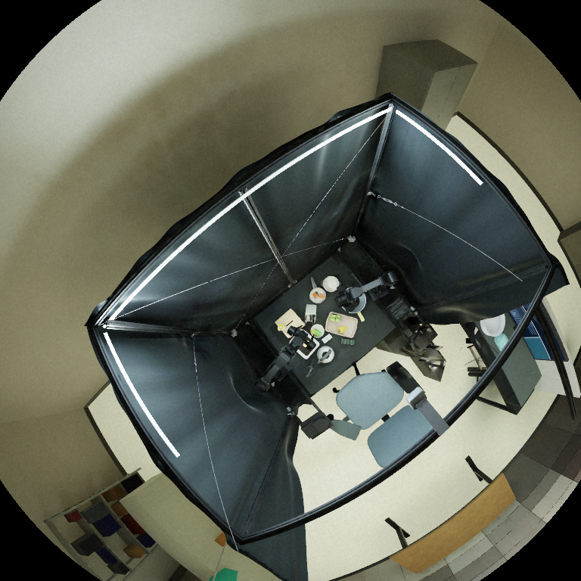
Operator: So how far is the beige toy tray seen at column 351, row 325 from the surface at column 104, row 365 in meters? A rough figure will do.
Robot: Around 1.5 m, point to point.
Operator: So how far is the surface at column 402, row 312 from the surface at column 275, row 331 in meters? A rough figure will do.
Robot: Around 1.0 m, point to point.
Operator: So how far is the surface at column 256, row 135 from the surface at column 311, row 150 in meters? A rough figure will do.
Robot: Around 1.0 m, point to point.
Operator: So how far is the surface at column 198, row 135 from the surface at column 284, row 297 in meters? A rough figure will do.
Robot: Around 1.3 m, point to point.
